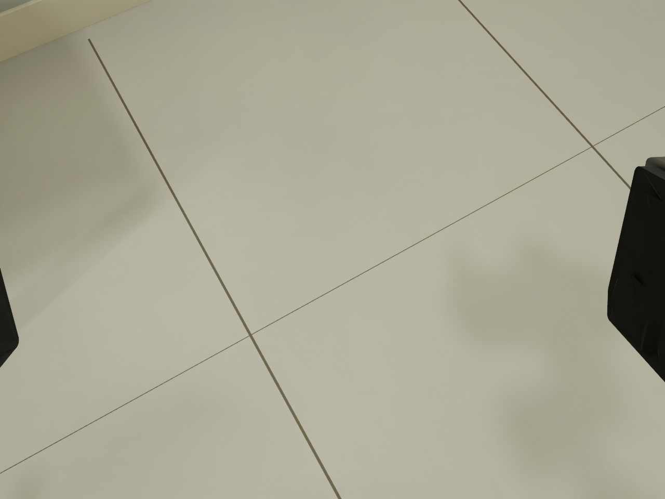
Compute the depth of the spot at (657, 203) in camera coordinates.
The depth is 7 centimetres.
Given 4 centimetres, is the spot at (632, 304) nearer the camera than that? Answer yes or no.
No.
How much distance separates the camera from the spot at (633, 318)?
I'd estimate 8 centimetres.
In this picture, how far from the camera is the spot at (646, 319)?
8 centimetres from the camera.
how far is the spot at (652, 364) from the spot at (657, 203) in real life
Around 2 centimetres, point to point.
